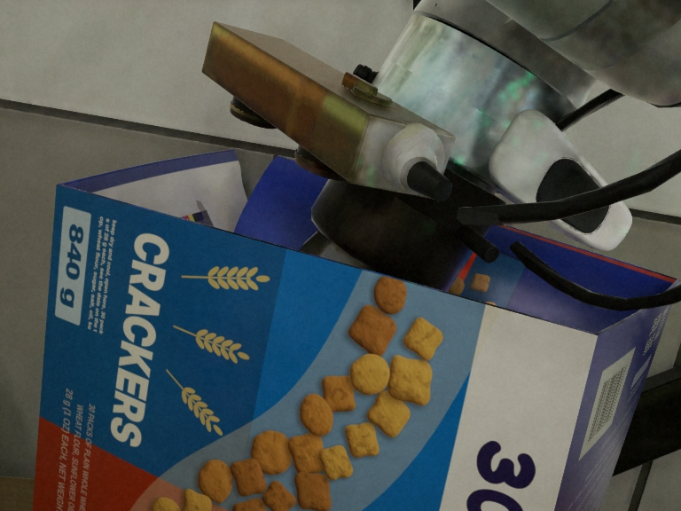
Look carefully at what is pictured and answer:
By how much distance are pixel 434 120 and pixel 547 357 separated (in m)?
0.110

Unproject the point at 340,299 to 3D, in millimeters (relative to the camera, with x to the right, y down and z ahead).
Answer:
(0, 16, 302)

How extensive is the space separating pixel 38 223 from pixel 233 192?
0.442 feet

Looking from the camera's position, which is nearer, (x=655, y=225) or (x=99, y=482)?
(x=99, y=482)

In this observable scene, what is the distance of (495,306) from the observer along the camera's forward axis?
279mm

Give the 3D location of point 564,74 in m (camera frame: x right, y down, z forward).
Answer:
(0.091, -0.074, 0.327)

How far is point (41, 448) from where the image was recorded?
0.387 m

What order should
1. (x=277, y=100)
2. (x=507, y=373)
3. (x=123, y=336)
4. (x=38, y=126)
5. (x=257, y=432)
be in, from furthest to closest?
(x=38, y=126), (x=123, y=336), (x=257, y=432), (x=277, y=100), (x=507, y=373)

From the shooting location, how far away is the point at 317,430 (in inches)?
12.27

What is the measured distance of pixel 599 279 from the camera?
40.8cm

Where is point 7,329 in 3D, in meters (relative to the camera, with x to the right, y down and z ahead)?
(-0.219, 0.049, 0.543)

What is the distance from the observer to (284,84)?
0.298 m

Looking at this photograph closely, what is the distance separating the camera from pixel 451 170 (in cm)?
34.2

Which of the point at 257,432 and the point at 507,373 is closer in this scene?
the point at 507,373

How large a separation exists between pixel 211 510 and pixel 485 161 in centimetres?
18.4

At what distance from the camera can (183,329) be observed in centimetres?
33.3

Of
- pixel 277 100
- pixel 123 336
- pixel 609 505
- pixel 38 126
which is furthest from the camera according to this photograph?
pixel 609 505

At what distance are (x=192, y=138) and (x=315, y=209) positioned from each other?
0.583ft

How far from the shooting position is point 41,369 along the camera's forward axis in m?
0.552

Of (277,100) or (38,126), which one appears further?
(38,126)

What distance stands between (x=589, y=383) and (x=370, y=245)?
0.365 feet

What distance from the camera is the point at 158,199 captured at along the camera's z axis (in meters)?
0.415

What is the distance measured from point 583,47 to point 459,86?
69mm
